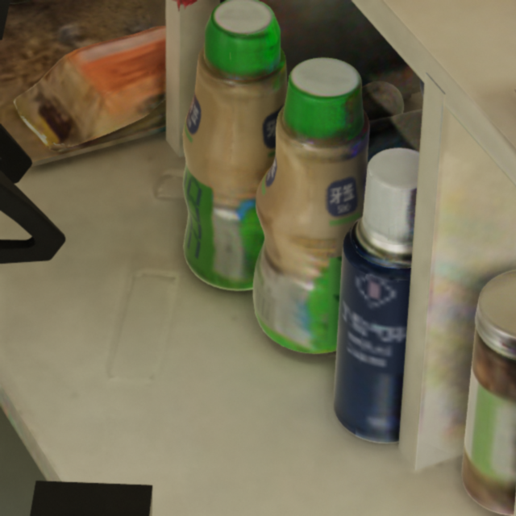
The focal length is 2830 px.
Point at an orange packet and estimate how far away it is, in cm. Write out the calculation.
Pixel: (68, 97)
Endpoints: (82, 47), (115, 130)
Span in the image = sqrt((115 - 82)^2 + (130 - 47)^2) = 89 px
True span ≈ 5.1 cm
Depth = focal length * true span / span in the image = 2830 * 5.1 / 89 = 162.2 cm
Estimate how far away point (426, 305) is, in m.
1.377
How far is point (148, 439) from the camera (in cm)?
145.5
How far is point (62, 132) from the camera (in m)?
1.625
